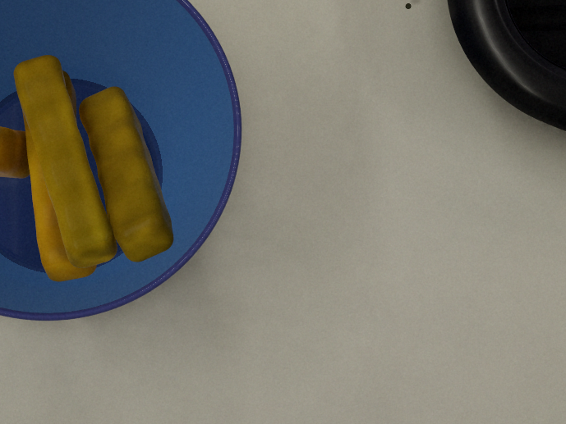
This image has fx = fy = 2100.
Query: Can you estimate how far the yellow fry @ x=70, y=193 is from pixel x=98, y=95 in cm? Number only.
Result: 3.7
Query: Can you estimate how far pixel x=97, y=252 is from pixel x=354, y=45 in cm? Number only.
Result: 9.2
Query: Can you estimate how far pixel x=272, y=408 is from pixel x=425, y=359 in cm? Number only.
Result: 3.9
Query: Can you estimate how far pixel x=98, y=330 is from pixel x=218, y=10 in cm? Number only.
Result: 8.3
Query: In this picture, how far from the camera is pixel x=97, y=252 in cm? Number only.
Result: 46.2
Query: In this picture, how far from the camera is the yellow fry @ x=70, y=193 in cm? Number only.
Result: 46.6
